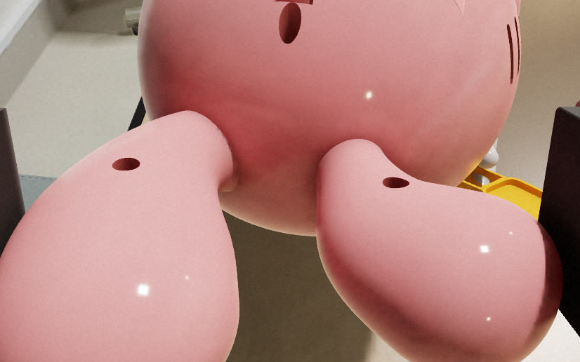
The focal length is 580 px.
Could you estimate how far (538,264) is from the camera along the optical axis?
0.076 metres

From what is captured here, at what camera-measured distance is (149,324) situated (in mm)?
69

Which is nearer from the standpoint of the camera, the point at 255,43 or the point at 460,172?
the point at 255,43

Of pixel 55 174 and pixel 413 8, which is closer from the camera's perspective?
pixel 413 8

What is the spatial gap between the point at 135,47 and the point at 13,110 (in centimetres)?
31.6

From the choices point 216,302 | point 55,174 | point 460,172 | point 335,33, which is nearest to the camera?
point 216,302

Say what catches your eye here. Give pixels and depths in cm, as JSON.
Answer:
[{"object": "pink toy", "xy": [130, 273], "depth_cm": 7.1}]

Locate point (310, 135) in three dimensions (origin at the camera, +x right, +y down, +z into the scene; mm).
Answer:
(4, -8, 103)

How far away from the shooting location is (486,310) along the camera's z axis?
0.073 m

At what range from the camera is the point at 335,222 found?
0.089 meters

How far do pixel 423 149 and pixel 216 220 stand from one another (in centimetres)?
4.4

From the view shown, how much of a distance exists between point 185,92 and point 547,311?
0.072 metres

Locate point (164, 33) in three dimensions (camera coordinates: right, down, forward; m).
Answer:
(-0.024, -0.028, 0.113)

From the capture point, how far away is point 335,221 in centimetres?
8.9

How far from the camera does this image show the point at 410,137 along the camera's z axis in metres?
0.106

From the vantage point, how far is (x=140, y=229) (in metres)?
0.077

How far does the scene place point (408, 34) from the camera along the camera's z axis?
0.331 ft
